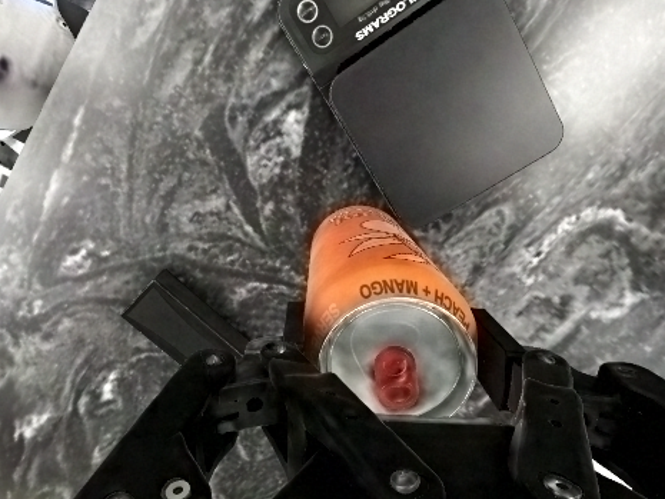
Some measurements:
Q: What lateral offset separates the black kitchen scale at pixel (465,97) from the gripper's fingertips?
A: Right by 74 mm
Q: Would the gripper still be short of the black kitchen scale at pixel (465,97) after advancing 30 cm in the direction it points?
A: No
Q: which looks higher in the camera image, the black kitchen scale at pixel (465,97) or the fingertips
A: The black kitchen scale at pixel (465,97)
